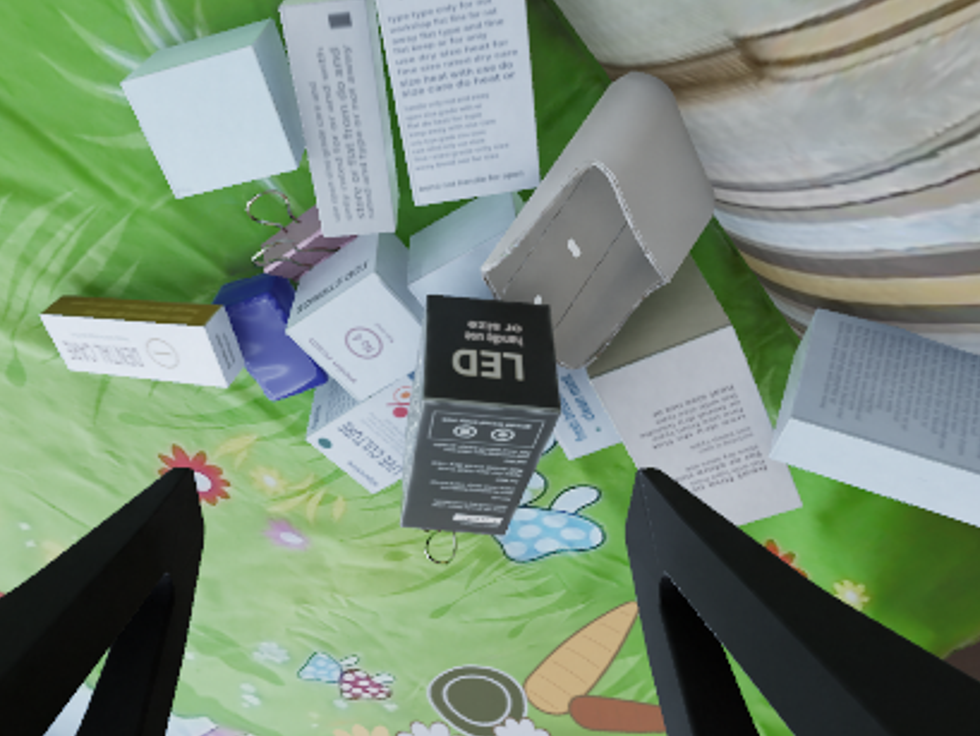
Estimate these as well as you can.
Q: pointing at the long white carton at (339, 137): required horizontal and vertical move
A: 22 millimetres left, then 13 millimetres up
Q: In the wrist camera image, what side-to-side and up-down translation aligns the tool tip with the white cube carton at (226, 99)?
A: 54 millimetres left, then 26 millimetres up
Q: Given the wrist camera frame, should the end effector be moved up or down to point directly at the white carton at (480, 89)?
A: Up
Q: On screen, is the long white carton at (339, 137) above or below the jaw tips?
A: Above
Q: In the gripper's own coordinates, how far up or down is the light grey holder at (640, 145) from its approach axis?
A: 16 millimetres up
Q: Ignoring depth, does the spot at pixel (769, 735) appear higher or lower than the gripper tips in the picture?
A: Lower
